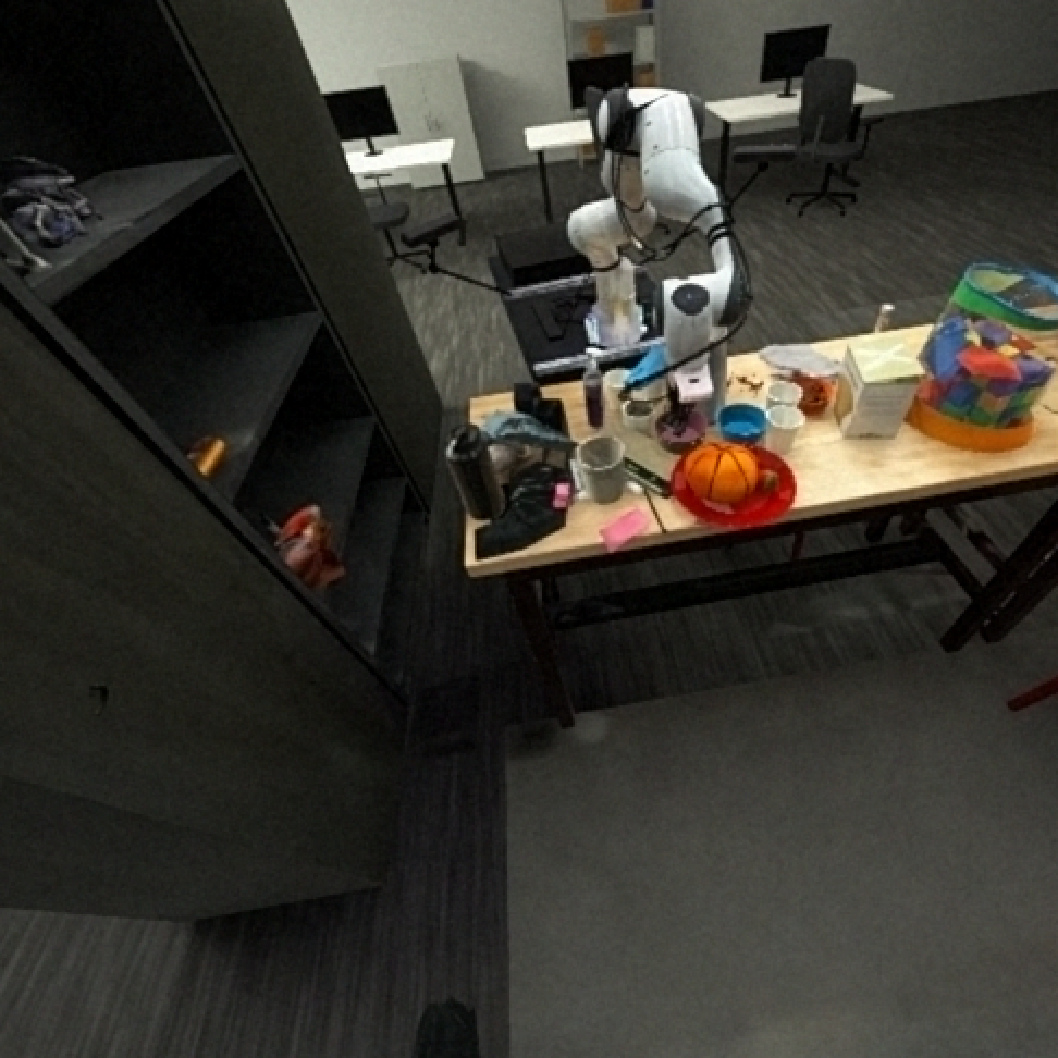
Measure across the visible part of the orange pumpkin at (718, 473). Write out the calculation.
True size ~ 14.3 cm
Opposite edges: (684, 473), (757, 473)
Size in the image = 757 - 684 = 73 px
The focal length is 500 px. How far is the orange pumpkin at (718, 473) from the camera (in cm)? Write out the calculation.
Depth = focal length * true size / size in the image = 500 * 14.3 / 73 = 97.9 cm
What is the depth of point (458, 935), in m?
1.371
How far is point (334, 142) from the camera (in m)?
2.014
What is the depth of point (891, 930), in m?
1.299
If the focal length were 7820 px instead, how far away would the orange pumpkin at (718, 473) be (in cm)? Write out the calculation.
Depth = focal length * true size / size in the image = 7820 * 14.3 / 73 = 1531.9 cm
